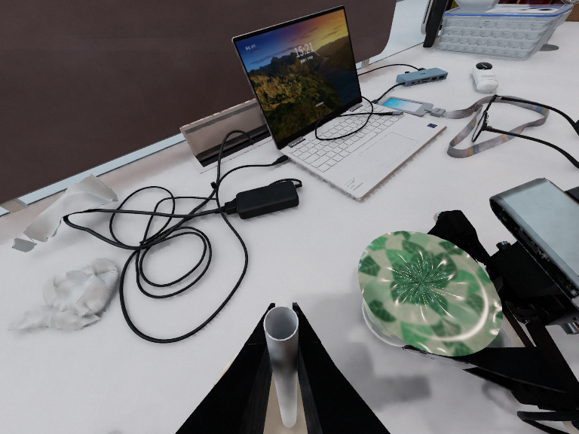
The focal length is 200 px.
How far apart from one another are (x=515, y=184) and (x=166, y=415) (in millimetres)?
542

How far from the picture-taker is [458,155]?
0.372m

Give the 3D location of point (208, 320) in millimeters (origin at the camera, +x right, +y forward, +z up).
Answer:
(-95, 239, -121)

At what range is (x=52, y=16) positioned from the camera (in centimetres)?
31.6

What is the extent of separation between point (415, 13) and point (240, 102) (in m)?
1.462

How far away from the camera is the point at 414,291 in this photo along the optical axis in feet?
0.492

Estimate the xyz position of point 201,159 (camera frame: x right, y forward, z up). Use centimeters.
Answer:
(-21.9, 51.2, 14.4)

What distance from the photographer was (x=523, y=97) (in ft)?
1.586

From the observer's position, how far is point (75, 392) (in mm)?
212

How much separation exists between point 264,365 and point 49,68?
563 mm

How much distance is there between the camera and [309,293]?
0.250 m

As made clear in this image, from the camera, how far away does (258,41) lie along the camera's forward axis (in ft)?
1.210

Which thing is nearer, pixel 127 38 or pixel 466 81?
pixel 127 38

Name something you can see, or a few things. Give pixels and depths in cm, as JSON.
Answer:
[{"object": "white tube", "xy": [283, 347], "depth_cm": 6.5}, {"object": "silver laptop", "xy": [313, 59], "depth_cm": 43.6}, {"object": "black power adapter cord", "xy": [147, 338], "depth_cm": 23.3}, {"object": "clear plastic container", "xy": [510, 38], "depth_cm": 60.6}, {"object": "tissue ball", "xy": [81, 300], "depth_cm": 25.3}]

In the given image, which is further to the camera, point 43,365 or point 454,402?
point 43,365

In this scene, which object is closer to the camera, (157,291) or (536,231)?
(536,231)

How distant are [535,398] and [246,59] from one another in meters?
0.521

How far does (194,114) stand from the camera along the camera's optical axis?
507 mm
